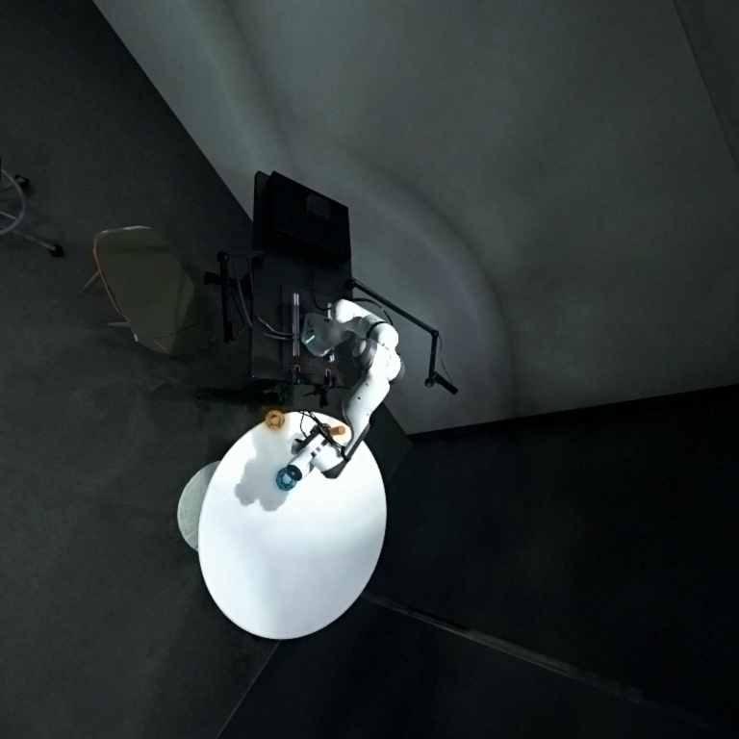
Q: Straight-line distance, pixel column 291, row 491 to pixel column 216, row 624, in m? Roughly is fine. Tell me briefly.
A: My estimate is 1.3 m.
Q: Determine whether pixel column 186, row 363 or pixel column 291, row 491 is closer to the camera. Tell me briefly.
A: The nearer one is pixel column 291, row 491.
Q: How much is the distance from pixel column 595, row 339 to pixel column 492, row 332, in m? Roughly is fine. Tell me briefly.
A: Roughly 0.6 m in a straight line.
